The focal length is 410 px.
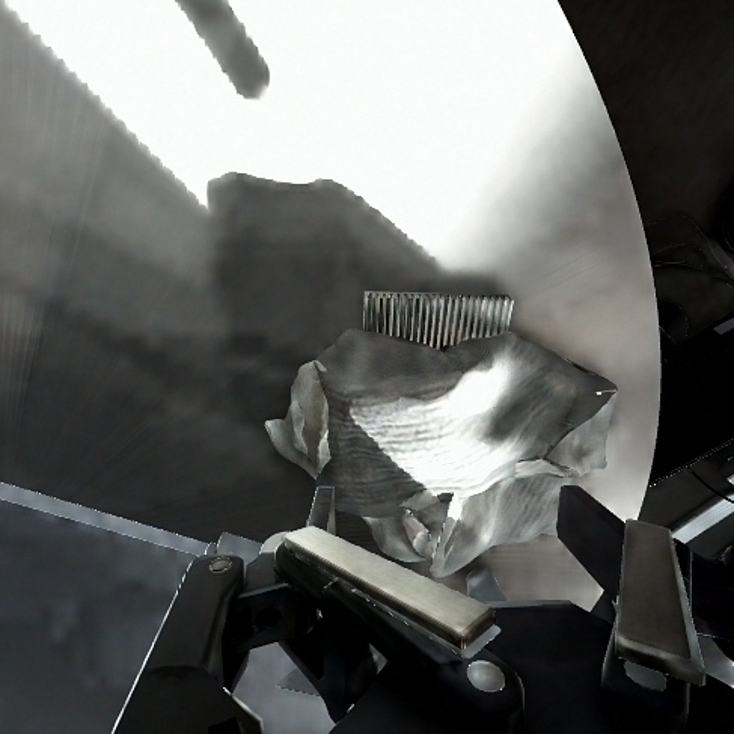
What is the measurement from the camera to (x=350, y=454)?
206 millimetres

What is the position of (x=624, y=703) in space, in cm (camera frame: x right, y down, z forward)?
(4.0, 5.2, 6.3)

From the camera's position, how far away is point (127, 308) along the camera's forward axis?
0.745 feet

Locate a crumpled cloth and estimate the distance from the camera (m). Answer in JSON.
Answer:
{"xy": [434, 464], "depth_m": 0.194}

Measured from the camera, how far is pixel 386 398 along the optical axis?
0.180 metres

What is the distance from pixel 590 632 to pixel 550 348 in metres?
0.183

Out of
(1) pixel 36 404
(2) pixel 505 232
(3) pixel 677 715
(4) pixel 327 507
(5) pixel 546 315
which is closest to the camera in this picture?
(3) pixel 677 715

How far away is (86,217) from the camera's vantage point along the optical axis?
205 millimetres

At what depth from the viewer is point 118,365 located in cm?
24.3

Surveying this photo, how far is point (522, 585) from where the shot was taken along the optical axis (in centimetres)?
34.6

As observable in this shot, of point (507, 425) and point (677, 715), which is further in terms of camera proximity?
point (507, 425)

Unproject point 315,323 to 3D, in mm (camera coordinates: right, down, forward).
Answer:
(-29, -24, 232)

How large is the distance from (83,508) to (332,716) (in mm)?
176

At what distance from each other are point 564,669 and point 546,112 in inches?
8.25

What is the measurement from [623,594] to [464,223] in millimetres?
176

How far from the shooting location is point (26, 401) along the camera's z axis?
0.834 feet

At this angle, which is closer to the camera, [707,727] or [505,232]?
[707,727]

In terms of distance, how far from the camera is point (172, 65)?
0.177m
